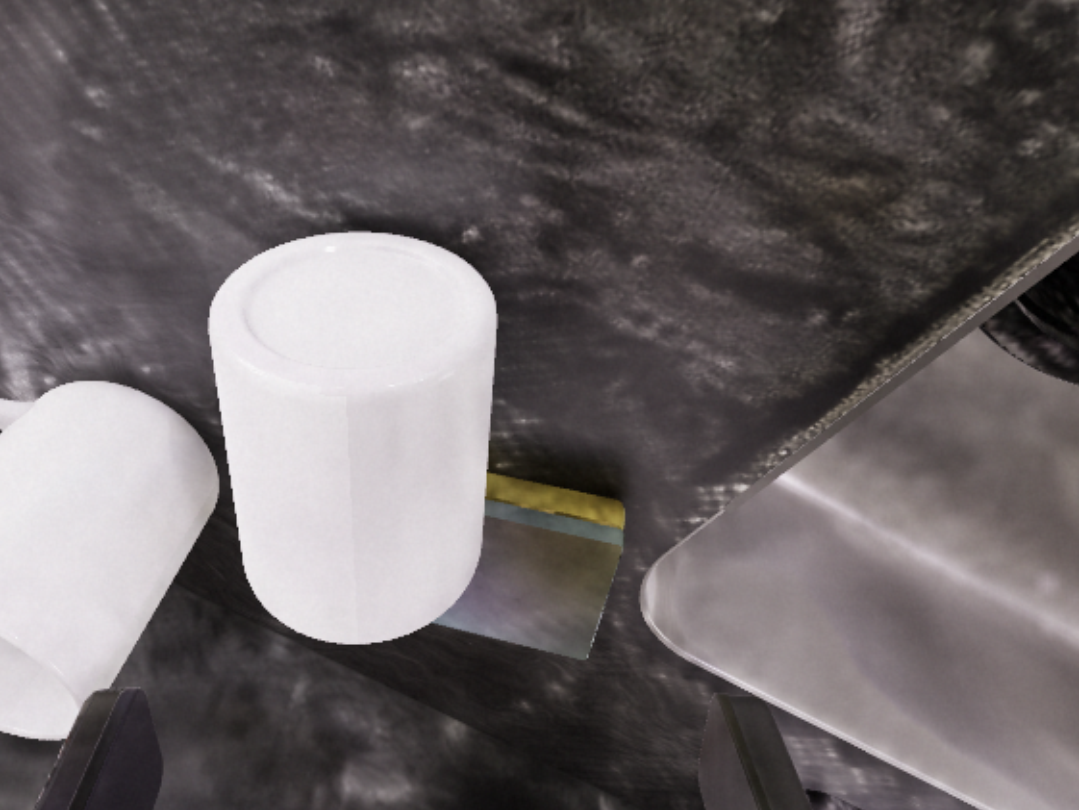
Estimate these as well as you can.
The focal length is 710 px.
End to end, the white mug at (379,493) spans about 11 cm.
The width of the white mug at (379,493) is 6 cm.
